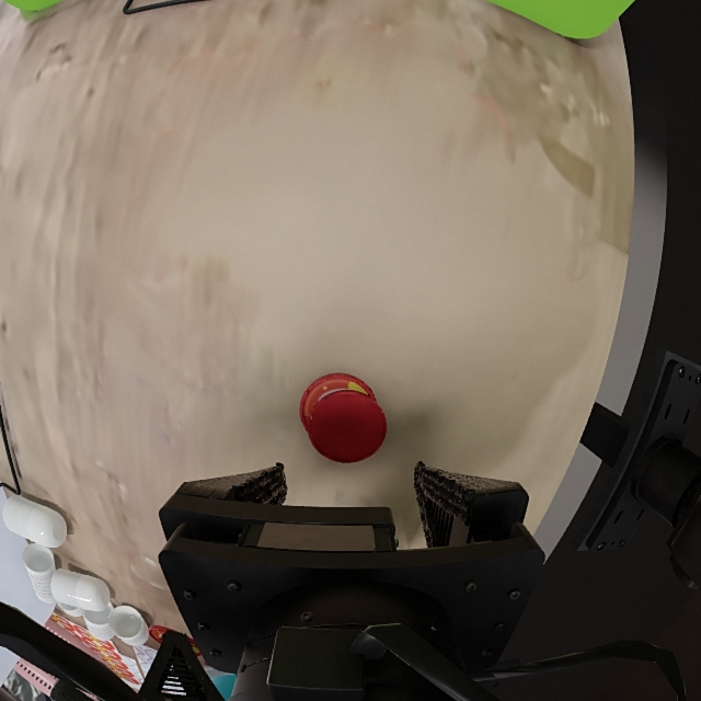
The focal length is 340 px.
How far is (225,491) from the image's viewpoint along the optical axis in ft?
0.32

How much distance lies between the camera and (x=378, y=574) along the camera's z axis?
0.222 feet

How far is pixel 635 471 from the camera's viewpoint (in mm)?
215

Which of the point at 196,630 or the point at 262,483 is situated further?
the point at 262,483

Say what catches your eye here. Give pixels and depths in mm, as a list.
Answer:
- nested white cup (37, 554): 254 mm
- red lid (364, 425): 212 mm
- white cylindrical container (41, 517): 214 mm

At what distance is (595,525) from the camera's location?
9.48 inches

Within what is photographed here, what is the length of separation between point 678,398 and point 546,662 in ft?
0.85

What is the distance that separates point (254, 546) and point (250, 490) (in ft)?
0.13

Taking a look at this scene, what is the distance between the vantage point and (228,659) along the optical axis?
7.5 cm

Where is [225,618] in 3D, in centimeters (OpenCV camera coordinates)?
(-3.5, 7.6, 7.1)

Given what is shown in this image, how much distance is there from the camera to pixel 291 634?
4.6 cm

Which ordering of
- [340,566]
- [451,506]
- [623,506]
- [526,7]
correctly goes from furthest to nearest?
[623,506] → [526,7] → [451,506] → [340,566]

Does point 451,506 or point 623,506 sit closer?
point 451,506

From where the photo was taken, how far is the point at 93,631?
0.24 m

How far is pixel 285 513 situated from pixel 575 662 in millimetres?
132

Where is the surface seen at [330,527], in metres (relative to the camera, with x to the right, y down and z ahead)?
(-0.005, 0.047, 0.083)

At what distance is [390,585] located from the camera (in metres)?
0.07

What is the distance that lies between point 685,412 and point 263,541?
0.36m
